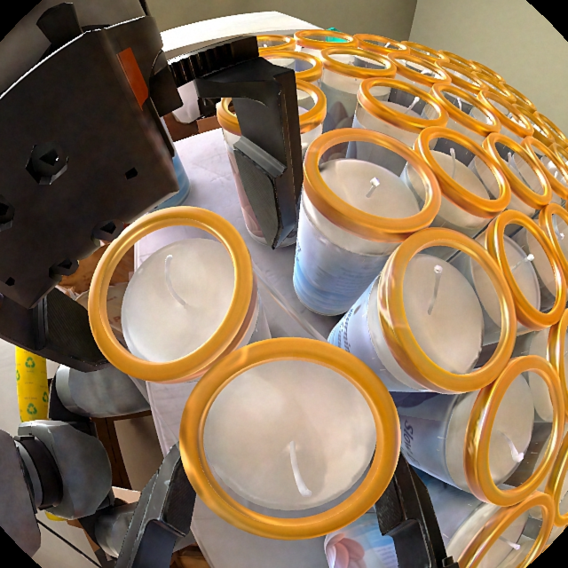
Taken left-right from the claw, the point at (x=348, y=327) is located 1.4 inches to the right.
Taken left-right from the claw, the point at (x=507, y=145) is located 7.3 inches to the right.
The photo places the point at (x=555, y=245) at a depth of 3.7 inches.
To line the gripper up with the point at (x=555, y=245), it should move 6.6 inches to the right and 3.5 inches up.
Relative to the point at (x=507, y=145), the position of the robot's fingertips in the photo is lower.
